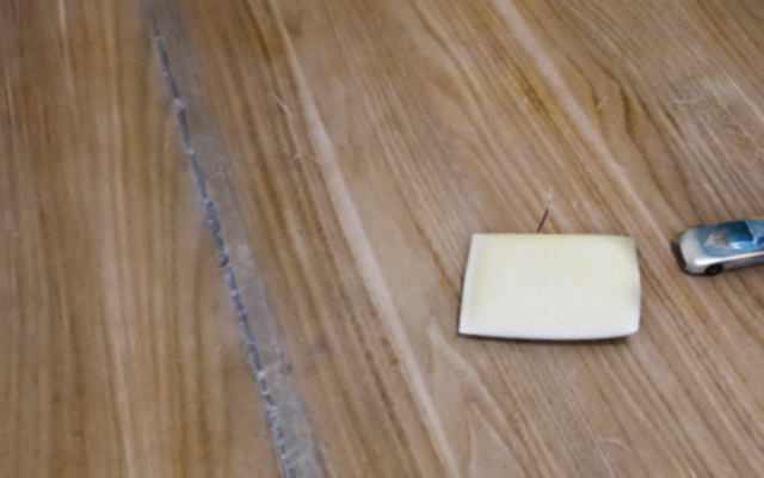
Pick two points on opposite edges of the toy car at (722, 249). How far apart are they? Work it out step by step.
Real span ≈ 2.7 cm
Edges: (718, 223), (726, 267)
Span in pixels = √((726 − 718)² + (267 − 223)²) = 45 px
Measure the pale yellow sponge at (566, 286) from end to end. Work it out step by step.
Real span ≈ 10.5 cm
Edges: (463, 286), (639, 286)
Span in pixels = 639 − 463 = 176 px
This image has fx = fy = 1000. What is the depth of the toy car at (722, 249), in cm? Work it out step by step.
Distance = focal length × real span ÷ span in pixels = 1000 × 2.7 ÷ 45 = 60.0 cm
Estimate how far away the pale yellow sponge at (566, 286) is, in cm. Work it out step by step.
Distance = focal length × real span ÷ span in pixels = 1000 × 10.5 ÷ 176 = 59.7 cm
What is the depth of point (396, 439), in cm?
56.6
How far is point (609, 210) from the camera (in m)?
0.65
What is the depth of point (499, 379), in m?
0.58
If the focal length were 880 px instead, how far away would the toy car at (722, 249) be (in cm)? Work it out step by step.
Distance = focal length × real span ÷ span in pixels = 880 × 2.7 ÷ 45 = 52.8 cm
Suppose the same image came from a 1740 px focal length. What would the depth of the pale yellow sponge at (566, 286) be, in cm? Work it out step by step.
Distance = focal length × real span ÷ span in pixels = 1740 × 10.5 ÷ 176 = 103.8 cm
